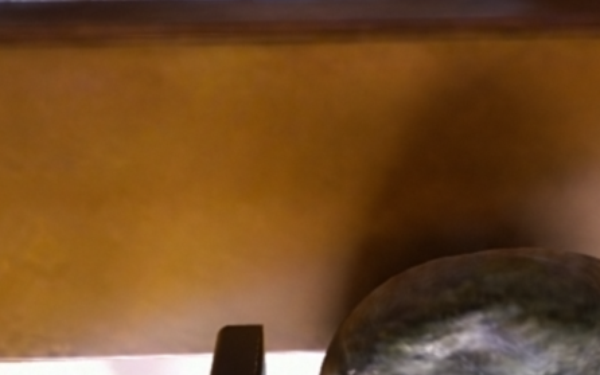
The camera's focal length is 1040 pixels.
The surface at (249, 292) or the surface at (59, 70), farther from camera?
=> surface at (249, 292)
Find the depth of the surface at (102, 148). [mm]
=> 160
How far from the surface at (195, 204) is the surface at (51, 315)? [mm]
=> 34
